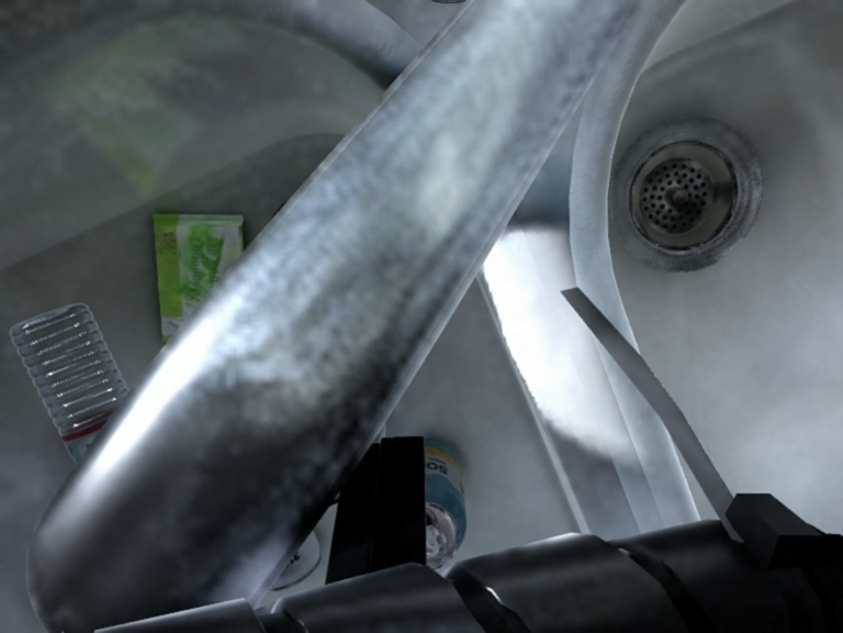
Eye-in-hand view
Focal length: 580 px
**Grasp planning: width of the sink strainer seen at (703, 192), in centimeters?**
8.1

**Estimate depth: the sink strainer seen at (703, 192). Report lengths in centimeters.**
45.6

